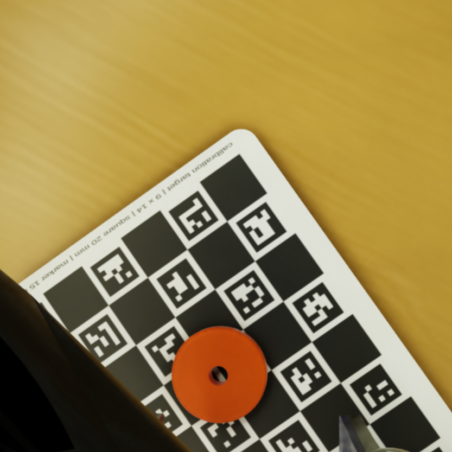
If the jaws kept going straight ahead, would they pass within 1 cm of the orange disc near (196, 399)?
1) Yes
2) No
2
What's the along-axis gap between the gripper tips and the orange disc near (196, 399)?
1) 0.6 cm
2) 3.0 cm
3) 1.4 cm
2
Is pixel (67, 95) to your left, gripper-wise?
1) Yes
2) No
1
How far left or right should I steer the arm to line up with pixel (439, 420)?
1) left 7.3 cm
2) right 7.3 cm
2
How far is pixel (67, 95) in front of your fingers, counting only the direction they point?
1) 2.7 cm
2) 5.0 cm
2
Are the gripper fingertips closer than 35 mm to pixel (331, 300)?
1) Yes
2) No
2
